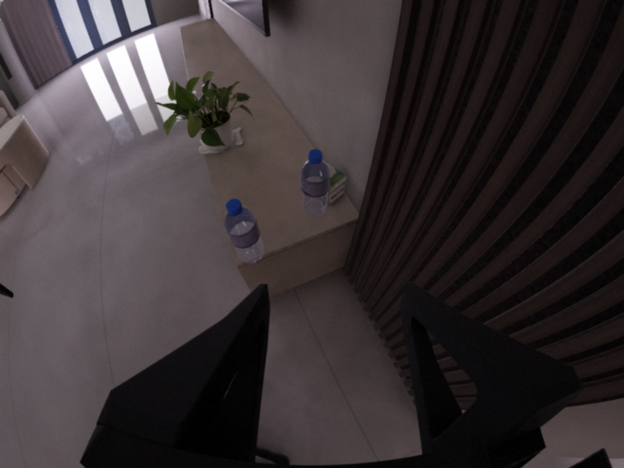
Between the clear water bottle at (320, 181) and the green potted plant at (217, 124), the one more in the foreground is the clear water bottle.
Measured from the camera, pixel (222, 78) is 1159 mm away.
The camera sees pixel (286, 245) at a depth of 671 mm.
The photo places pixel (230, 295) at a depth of 895 mm.
